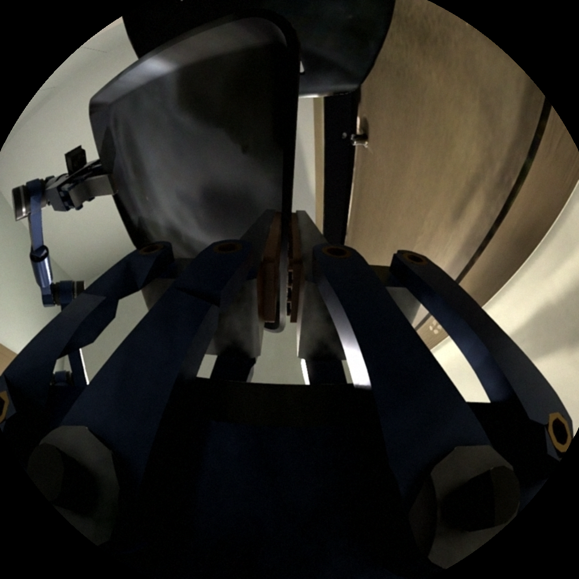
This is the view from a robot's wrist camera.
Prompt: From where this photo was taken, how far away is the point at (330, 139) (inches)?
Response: approx. 28.8 in

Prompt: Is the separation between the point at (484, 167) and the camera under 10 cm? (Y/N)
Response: N

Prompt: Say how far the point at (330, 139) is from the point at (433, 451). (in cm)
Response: approx. 95.5 cm

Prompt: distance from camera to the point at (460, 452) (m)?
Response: approx. 0.010 m

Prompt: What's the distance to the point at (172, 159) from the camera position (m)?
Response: approx. 0.119 m

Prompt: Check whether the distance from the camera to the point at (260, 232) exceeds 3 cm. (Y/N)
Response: Y

